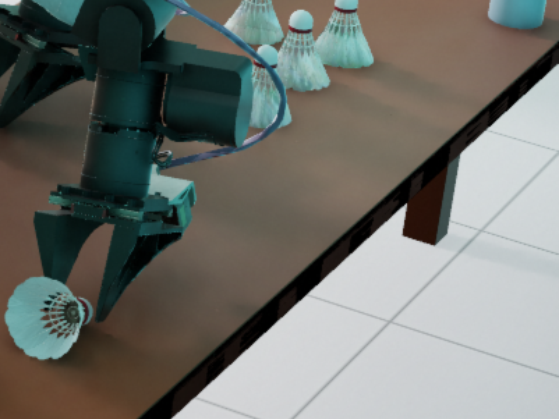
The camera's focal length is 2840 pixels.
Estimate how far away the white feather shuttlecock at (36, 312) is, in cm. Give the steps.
Actual size ≈ 6.3 cm
Edges: (11, 295), (76, 340)
Size in pixels = √((76 - 11)² + (340 - 295)²) = 79 px
Distance from the camera = focal length · actual size / size in pixels = 2840 · 6.3 / 79 = 226.5 cm
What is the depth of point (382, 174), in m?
2.650
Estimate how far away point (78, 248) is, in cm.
234.3
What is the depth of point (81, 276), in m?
2.393
